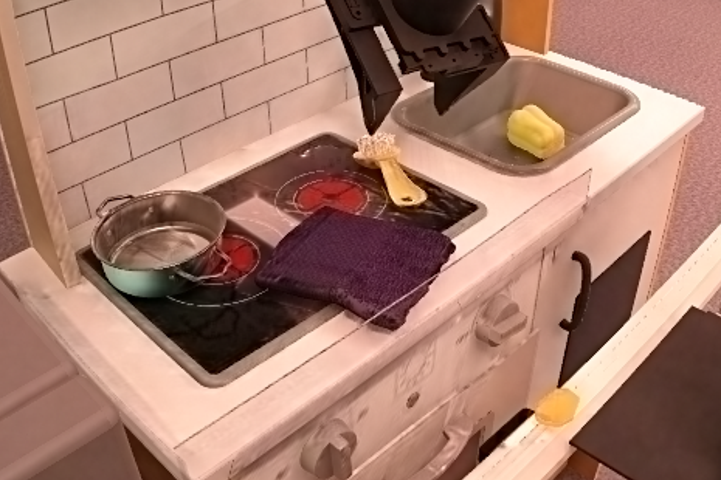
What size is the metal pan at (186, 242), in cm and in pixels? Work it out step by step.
Real size ≈ 9.3 cm
Edge pixels: (93, 251), (221, 237)
Size in the image = √((221 − 93)² + (251 − 237)²) = 129 px
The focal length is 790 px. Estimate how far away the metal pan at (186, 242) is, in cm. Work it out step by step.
Distance = focal length × real size ÷ size in the image = 790 × 9.3 ÷ 129 = 57.0 cm
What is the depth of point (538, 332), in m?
0.70
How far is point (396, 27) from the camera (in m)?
0.52
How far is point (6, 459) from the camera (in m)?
0.14
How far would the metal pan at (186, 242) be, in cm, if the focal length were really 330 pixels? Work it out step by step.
Distance = focal length × real size ÷ size in the image = 330 × 9.3 ÷ 129 = 23.8 cm
